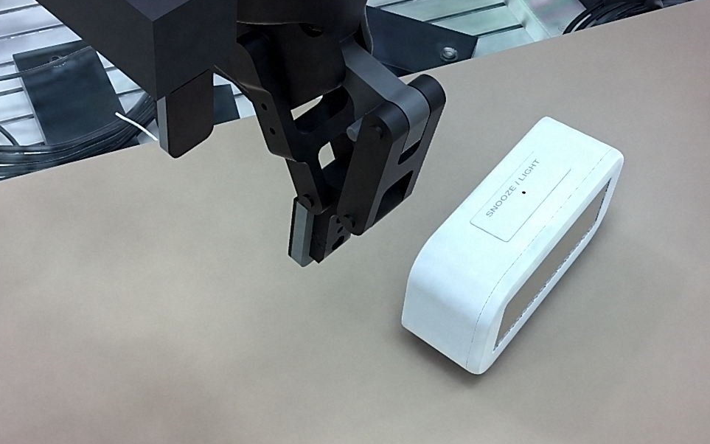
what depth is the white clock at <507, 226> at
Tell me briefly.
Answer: Approximately 53.2 cm.
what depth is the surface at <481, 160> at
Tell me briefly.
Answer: Approximately 65.4 cm.
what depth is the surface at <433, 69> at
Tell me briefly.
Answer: Approximately 69.9 cm.
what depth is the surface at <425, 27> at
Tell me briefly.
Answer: Approximately 92.4 cm.
